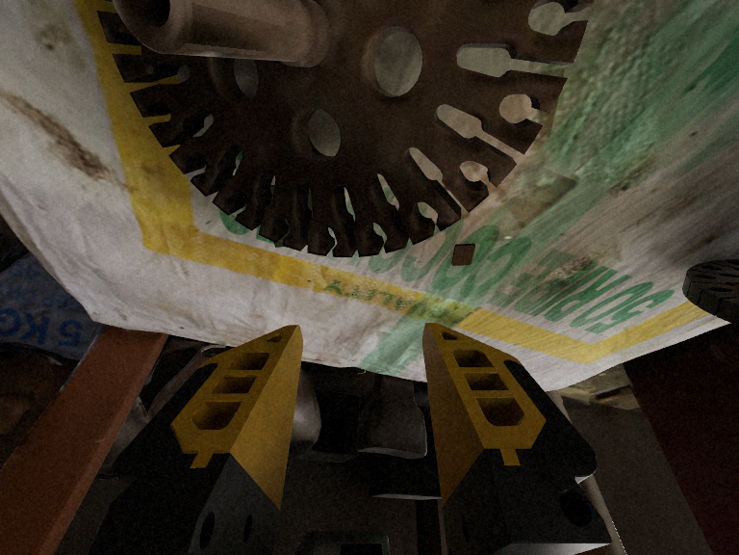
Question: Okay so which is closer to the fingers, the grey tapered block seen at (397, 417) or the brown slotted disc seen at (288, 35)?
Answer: The brown slotted disc.

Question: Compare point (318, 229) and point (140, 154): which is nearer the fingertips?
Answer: Point (318, 229).

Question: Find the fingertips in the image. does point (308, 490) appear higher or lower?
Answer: Lower.

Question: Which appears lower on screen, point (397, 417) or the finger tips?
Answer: Point (397, 417).

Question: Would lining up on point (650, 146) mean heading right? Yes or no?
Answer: Yes.

